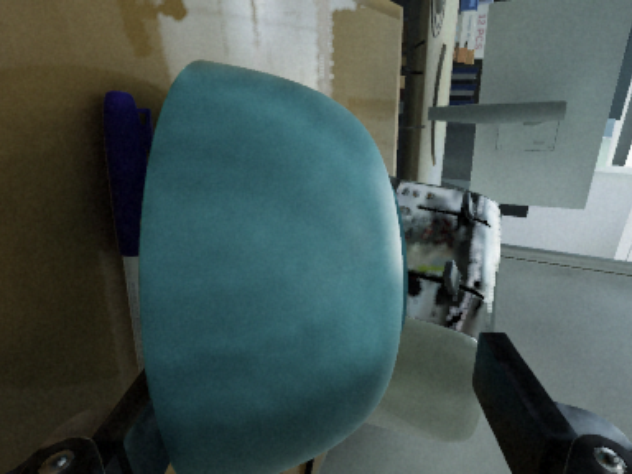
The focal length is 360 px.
Range to the surface at x=501, y=351? Report lengths in mm.
93 millimetres
Figure out whether the teal bowl near x=255, y=346 or the surface at x=455, y=272 is nearer the camera.
The teal bowl near x=255, y=346
Depth ordering question: the surface at x=540, y=341 in front of the surface at x=346, y=186 relative to the camera? Answer yes or no.
No
Camera-to-surface at x=415, y=384 range? Report lengths in mm.
371 millimetres
Work out how far the surface at x=512, y=275 is from the camera's viewpoint. Report lengths in mm.
886 millimetres
